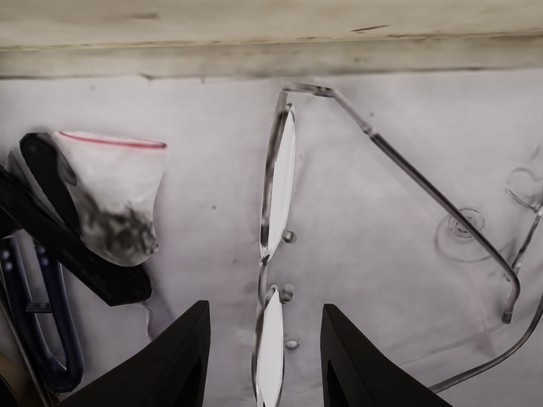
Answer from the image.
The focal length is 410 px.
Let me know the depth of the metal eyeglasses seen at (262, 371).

14.2cm.

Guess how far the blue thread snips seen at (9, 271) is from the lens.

The blue thread snips seen at (9, 271) sits about 16.2cm away.

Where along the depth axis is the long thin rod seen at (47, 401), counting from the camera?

17.4cm or so.

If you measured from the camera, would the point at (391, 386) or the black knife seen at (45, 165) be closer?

Should be the point at (391, 386).

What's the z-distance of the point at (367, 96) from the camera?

Depth: 15.1cm.

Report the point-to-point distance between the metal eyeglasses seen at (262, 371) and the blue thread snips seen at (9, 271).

The distance is about 10.7cm.

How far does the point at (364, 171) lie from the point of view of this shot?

About 15.9cm from the camera.

